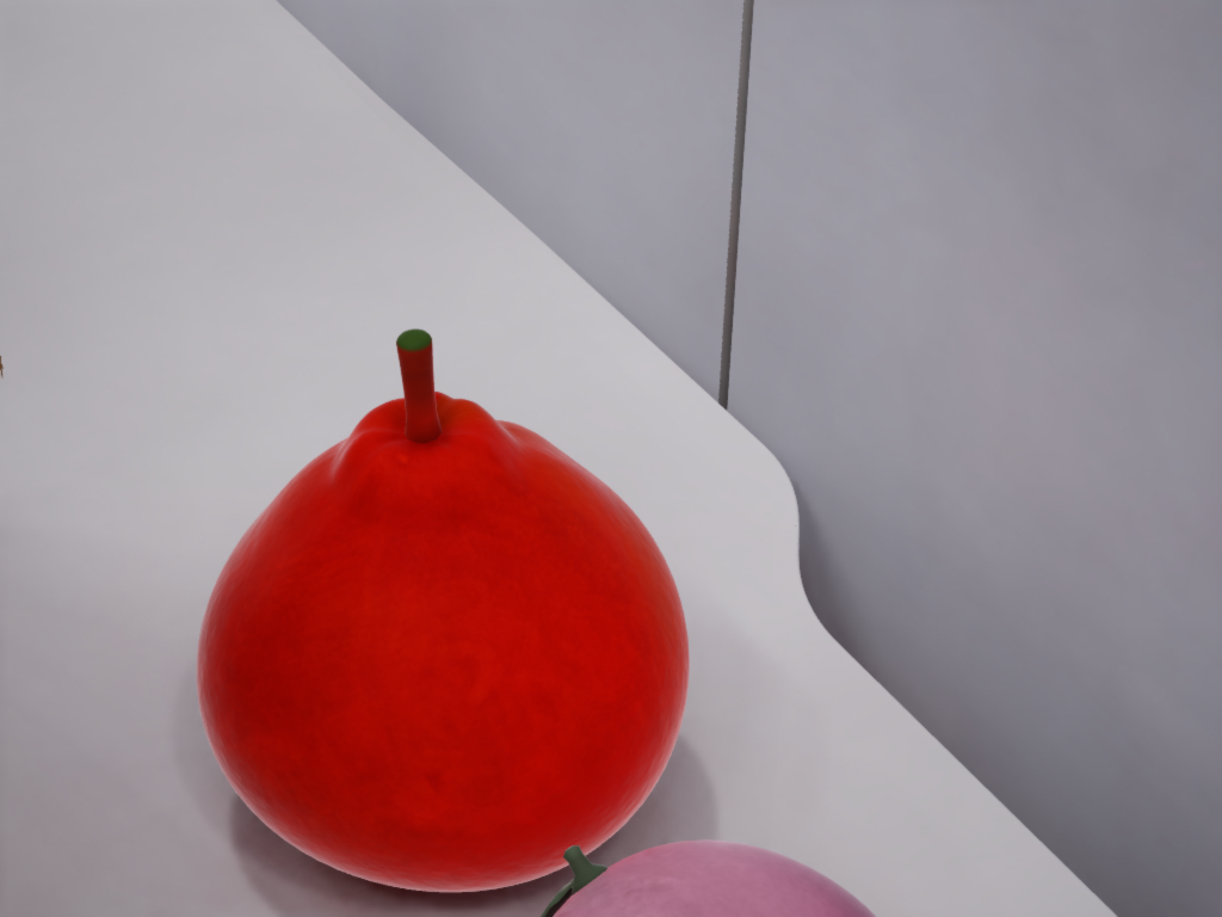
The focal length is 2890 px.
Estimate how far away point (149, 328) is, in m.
0.666
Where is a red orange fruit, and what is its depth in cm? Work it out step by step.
Position in the image: (492, 685)
Edges: (261, 512), (638, 808)
Span in pixels = sqrt((638 - 261)^2 + (808 - 512)^2) = 479 px
Real span ≈ 8.2 cm
Distance = focal length * real span / span in pixels = 2890 * 8.2 / 479 = 49.5 cm
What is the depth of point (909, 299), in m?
0.567
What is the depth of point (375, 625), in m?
0.472
